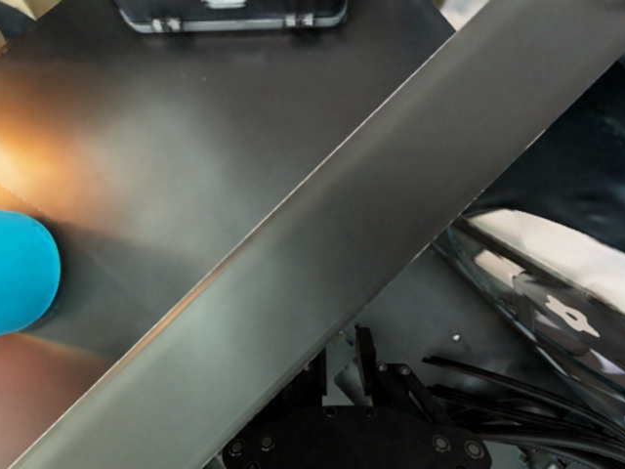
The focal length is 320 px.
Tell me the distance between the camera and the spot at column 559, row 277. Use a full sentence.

In camera coordinates, the spot at column 559, row 277 has a depth of 107 mm.

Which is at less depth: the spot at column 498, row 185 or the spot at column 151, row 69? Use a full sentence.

Checking the spot at column 498, row 185 against the spot at column 151, row 69, the one with less depth is the spot at column 498, row 185.

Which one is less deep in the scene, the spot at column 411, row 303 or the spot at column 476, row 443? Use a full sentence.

Of the spot at column 411, row 303 and the spot at column 476, row 443, the lower depth value goes to the spot at column 476, row 443.

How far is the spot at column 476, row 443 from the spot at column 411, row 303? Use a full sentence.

The distance separating the spot at column 476, row 443 and the spot at column 411, row 303 is roughly 91 mm.

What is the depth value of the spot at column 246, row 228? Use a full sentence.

The camera's distance to the spot at column 246, row 228 comes out to 220 mm.

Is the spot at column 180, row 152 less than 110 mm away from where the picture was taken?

no

